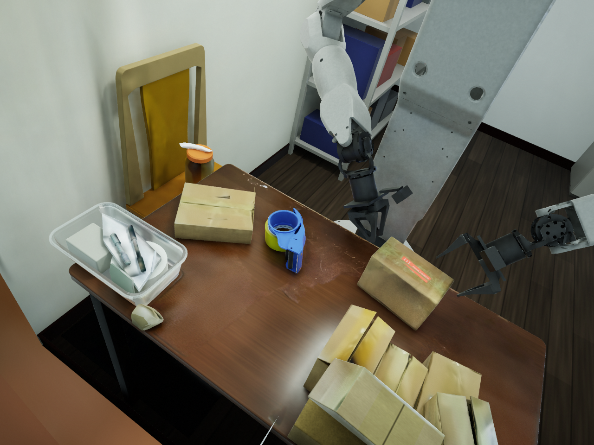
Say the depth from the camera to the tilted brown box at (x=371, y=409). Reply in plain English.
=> I'd estimate 53.4 cm.
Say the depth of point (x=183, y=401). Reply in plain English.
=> I'd estimate 139.0 cm.
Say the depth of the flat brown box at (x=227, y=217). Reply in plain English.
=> I'd estimate 95.0 cm.
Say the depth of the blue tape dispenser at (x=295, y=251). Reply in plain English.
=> I'd estimate 88.2 cm.
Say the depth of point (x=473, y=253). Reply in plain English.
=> I'd estimate 225.9 cm.
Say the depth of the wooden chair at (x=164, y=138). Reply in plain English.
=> I'd estimate 136.5 cm.
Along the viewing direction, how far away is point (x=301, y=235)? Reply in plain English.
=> It's roughly 92.1 cm from the lens.
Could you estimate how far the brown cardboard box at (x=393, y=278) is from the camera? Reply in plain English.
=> Somewhere near 85.6 cm.
